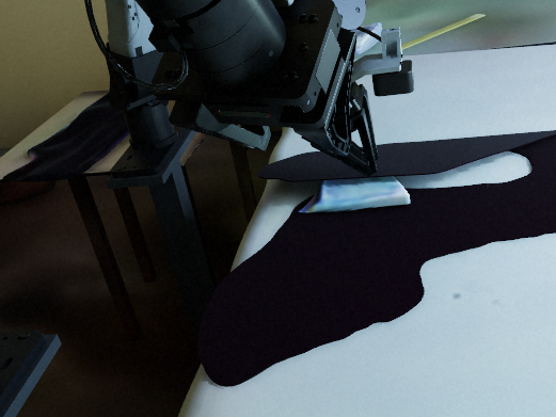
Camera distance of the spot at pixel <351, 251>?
The camera is 0.694 m from the spot at pixel <351, 251>.
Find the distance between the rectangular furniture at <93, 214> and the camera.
I'd estimate 1.873 m.
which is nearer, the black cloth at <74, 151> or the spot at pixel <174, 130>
The spot at pixel <174, 130>, by the look of it.
